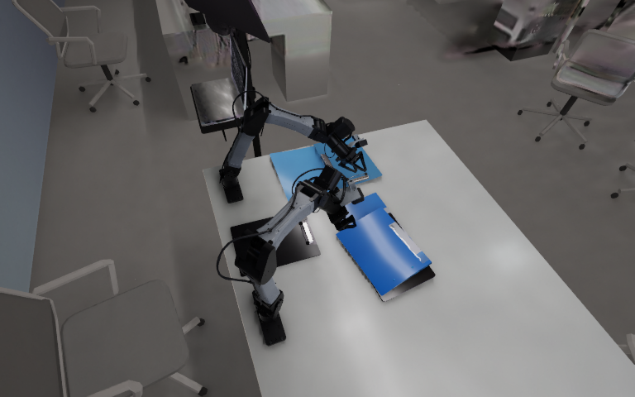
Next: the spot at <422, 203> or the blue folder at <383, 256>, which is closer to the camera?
The blue folder at <383, 256>
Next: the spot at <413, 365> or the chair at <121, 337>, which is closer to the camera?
The spot at <413, 365>
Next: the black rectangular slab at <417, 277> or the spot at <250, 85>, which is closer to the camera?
The black rectangular slab at <417, 277>
